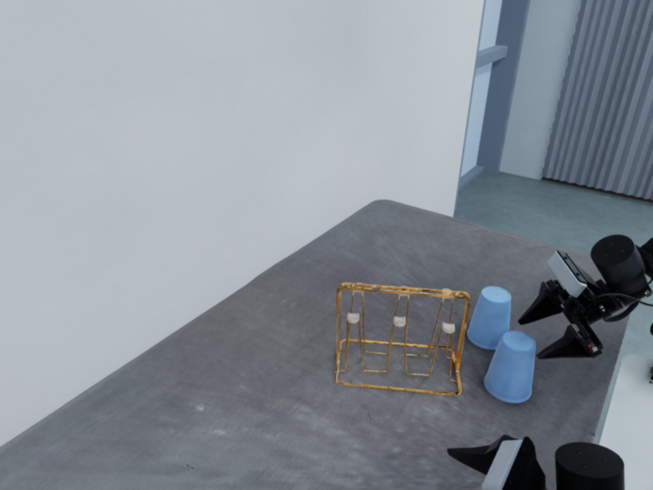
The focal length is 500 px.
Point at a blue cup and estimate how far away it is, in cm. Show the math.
Position in the image: (507, 376)
Opposite edges: (506, 402), (513, 330)
Size in the image = sqrt((513 - 506)**2 + (402 - 330)**2) = 72 px
Actual size ~ 12.7 cm
Distance from the camera = focal length * actual size / size in the image = 500 * 12.7 / 72 = 88.2 cm
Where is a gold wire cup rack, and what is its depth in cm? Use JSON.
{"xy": [350, 316], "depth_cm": 86.4}
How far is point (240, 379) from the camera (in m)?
0.931
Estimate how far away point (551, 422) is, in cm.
84.8
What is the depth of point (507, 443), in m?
0.548
